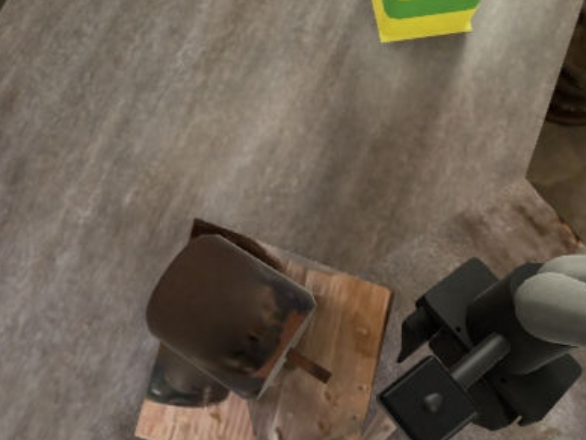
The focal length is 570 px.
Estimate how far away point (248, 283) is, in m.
0.427
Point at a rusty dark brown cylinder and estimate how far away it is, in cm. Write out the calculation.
Location: (246, 321)
Edge pixels: (164, 270), (327, 379)
Apparent size = sqrt((327 - 164)**2 + (379 - 270)**2) = 196 px
Actual size ~ 15.0 cm
Distance = focal length * actual size / apparent size = 570 * 15.0 / 196 = 43.6 cm
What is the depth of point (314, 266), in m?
0.525
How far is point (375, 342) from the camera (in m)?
0.500
